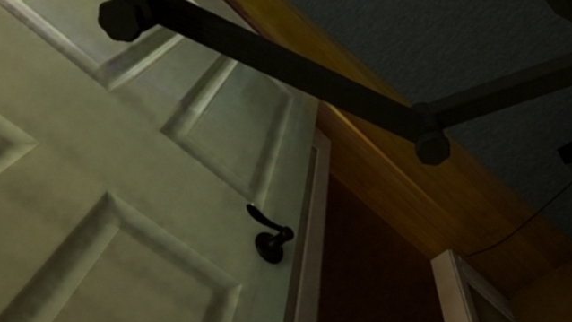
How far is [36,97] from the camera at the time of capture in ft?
2.222

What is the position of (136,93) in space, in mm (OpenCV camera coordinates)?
(-274, -127, 844)

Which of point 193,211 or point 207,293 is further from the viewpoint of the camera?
point 193,211

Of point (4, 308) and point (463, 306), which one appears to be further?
point (463, 306)

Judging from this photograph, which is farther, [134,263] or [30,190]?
[134,263]

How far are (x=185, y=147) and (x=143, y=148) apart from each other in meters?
0.106

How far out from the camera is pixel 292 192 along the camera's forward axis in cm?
102.2

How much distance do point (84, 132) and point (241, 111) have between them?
443 millimetres

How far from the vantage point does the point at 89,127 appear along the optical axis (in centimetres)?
71.1

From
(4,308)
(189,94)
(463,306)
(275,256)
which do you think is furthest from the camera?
(463,306)

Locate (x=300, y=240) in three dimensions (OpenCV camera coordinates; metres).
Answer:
(0.044, 0.212, 1.163)

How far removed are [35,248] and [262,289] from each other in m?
0.347

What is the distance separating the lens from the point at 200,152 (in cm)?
87.7

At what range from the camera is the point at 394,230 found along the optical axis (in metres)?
1.907

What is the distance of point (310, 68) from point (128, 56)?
0.672 m

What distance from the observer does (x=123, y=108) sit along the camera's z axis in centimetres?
79.3

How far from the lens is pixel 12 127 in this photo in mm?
622

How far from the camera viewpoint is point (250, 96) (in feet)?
3.861

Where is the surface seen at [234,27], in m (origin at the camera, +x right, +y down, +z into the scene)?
(-0.039, -0.105, 0.344)

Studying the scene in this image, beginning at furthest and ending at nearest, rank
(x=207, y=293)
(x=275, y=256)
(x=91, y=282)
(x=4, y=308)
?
(x=275, y=256) > (x=207, y=293) > (x=91, y=282) > (x=4, y=308)

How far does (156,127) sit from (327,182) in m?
0.755

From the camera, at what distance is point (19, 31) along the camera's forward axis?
0.734 metres

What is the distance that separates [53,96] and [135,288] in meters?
0.323
